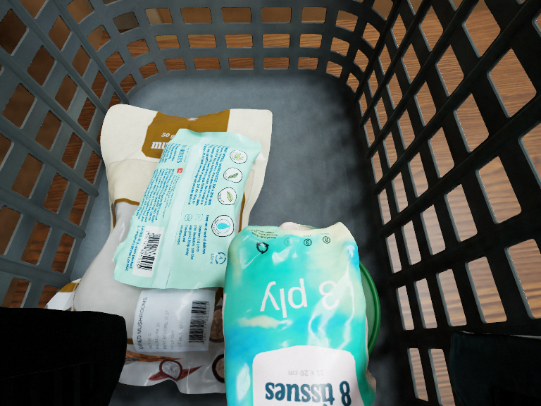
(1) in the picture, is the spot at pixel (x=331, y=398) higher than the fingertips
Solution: no
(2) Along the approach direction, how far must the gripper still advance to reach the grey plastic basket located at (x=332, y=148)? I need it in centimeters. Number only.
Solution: 19.4
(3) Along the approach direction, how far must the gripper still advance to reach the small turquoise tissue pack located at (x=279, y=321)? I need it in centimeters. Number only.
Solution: 2.6
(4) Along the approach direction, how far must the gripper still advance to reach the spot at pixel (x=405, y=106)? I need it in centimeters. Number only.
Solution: 11.3
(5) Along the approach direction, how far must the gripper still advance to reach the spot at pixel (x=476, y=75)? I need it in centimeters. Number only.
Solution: 5.1
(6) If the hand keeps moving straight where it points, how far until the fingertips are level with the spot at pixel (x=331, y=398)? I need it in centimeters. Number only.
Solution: 1.5
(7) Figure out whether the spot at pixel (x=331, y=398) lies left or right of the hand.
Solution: right
